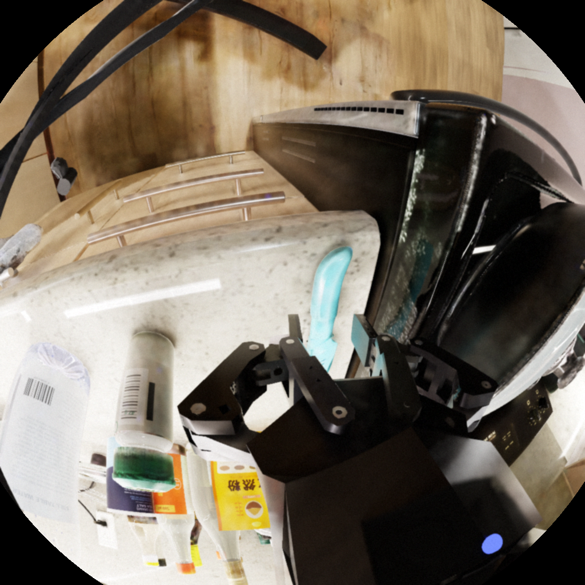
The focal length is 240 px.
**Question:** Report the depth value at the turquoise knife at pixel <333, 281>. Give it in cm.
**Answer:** 16.5 cm

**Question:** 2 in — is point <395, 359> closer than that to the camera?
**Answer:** No

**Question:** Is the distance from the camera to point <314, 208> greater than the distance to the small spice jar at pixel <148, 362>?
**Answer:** Yes

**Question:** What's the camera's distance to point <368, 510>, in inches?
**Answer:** 1.1 in

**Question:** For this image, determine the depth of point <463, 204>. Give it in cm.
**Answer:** 9.3 cm

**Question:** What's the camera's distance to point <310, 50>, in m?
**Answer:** 0.520 m

